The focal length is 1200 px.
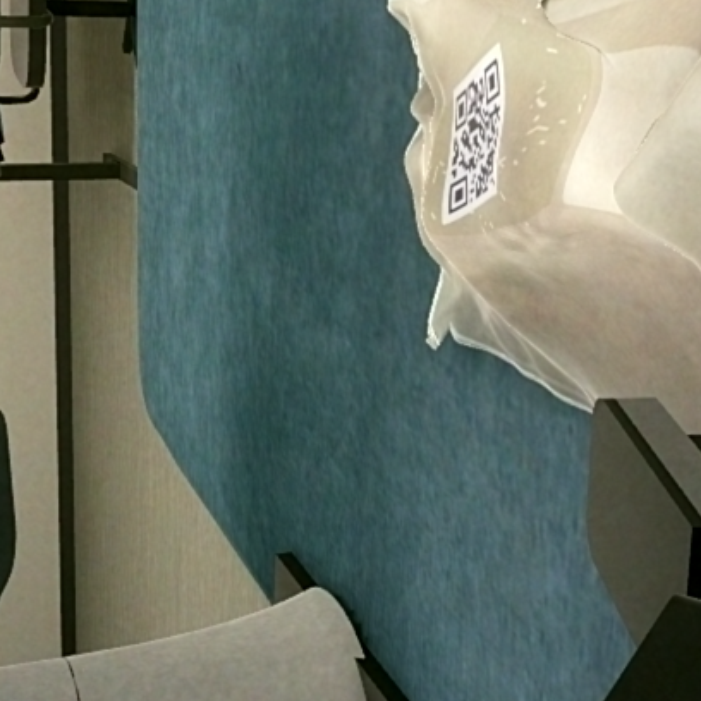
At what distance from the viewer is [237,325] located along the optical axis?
0.796 metres

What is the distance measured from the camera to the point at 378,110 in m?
0.561

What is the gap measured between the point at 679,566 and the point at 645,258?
7.03 inches

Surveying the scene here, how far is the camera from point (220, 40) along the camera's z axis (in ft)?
2.591

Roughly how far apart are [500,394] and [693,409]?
0.555 ft

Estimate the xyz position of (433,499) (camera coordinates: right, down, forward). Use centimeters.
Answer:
(3.7, 6.5, 53.6)

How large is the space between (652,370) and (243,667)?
13.97 inches

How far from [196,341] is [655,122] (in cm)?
66.6

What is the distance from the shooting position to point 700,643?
8.6 centimetres

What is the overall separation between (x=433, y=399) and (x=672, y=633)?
44.1 centimetres

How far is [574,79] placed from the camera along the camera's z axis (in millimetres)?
289

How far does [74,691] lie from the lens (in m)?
0.583

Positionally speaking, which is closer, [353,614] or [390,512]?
[390,512]

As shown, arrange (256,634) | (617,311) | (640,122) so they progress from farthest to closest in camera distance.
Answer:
(256,634)
(617,311)
(640,122)

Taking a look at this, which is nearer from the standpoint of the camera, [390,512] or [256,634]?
[390,512]

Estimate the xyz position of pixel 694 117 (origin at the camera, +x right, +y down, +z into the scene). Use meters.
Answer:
(0.068, -0.046, 0.236)

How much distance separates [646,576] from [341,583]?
530mm

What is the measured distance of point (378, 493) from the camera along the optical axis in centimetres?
59.3

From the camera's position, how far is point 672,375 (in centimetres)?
30.7

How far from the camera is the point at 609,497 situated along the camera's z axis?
0.477ft

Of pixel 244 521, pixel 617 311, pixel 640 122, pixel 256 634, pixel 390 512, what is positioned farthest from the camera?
pixel 244 521

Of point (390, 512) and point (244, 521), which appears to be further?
point (244, 521)

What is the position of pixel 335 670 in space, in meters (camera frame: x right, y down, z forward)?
(-0.007, 0.159, 0.608)
